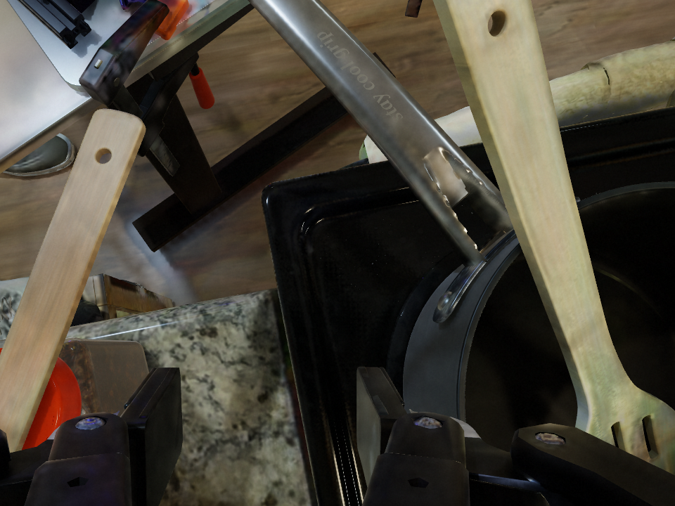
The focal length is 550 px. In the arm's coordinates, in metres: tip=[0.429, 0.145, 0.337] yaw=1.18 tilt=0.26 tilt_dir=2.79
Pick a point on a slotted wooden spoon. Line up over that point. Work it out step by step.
Slotted wooden spoon: pixel (521, 130)
Where the gripper would land: (284, 367)
Gap right in the picture ~ 0.081 m
Gap up in the picture ~ 0.084 m
Picture right, in the arm's axes = (cos(yaw), sin(yaw)) = (cos(1.18), sin(1.18)) = (0.381, 0.925)
Picture up, in the arm's axes = (-sin(yaw), cos(yaw)) = (-0.925, 0.381)
Move = gap right * picture right + gap up * picture up = 0.081 * (0.381, 0.925) + 0.084 * (-0.925, 0.381) = (-0.047, 0.107) m
Goal = tip + move = (0.429, 0.145) + (-0.047, 0.107) = (0.382, 0.252) m
Length of the move = sqrt((-0.047)**2 + 0.107**2) = 0.117 m
Lined up to begin with (within 0.02 m)? 0.117 >= 0.02, so no
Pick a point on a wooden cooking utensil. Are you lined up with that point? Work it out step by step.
Wooden cooking utensil: pixel (59, 306)
Where the gripper would land: (284, 367)
Gap right in the picture ~ -0.095 m
Gap up in the picture ~ 0.032 m
Picture right, in the arm's axes = (cos(yaw), sin(yaw)) = (cos(1.18), sin(1.18)) = (0.381, 0.925)
Picture up, in the arm's axes = (-sin(yaw), cos(yaw)) = (-0.925, 0.381)
Move = gap right * picture right + gap up * picture up = -0.095 * (0.381, 0.925) + 0.032 * (-0.925, 0.381) = (-0.066, -0.076) m
Goal = tip + move = (0.429, 0.145) + (-0.066, -0.076) = (0.363, 0.069) m
Length of the move = sqrt((-0.066)**2 + (-0.076)**2) = 0.101 m
Lined up (within 0.02 m)? 0.101 >= 0.02, so no
